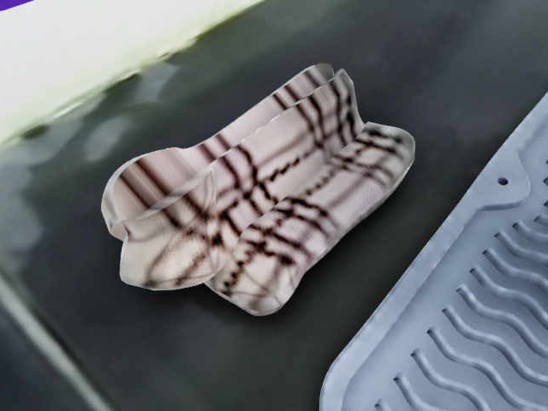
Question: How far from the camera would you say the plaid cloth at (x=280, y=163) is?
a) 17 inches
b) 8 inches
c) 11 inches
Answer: b)

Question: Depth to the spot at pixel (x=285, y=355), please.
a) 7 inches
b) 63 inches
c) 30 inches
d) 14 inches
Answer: a)

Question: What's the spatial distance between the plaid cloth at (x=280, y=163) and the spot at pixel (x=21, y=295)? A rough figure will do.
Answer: 5 inches

